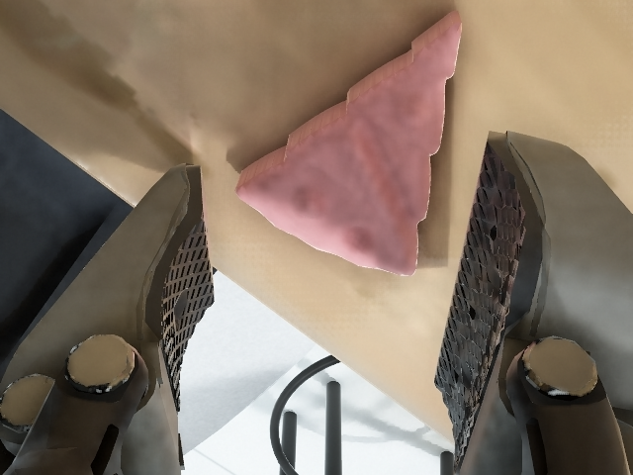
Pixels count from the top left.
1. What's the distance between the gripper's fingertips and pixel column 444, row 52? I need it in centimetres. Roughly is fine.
About 3 centimetres.
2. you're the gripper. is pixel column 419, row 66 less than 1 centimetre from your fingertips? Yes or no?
No.
